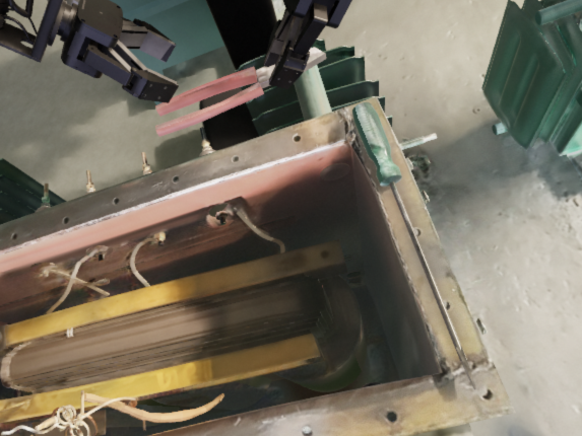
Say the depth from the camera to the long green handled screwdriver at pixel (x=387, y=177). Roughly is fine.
Estimated at 24 inches.
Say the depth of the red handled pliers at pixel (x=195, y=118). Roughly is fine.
Estimated at 22 inches.
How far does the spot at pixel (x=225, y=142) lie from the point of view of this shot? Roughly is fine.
Approximately 64 inches.
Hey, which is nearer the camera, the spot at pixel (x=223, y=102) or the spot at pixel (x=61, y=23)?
The spot at pixel (x=61, y=23) is nearer.
